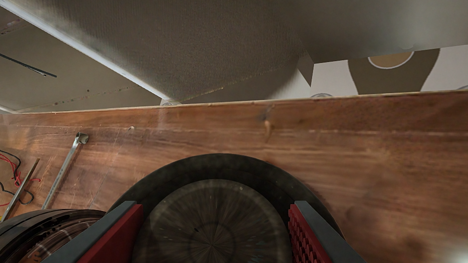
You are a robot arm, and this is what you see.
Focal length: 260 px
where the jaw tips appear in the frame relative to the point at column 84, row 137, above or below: below
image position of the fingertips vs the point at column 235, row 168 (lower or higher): lower
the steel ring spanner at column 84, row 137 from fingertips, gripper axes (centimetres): left 21.1, up 0.5, forward 27.6
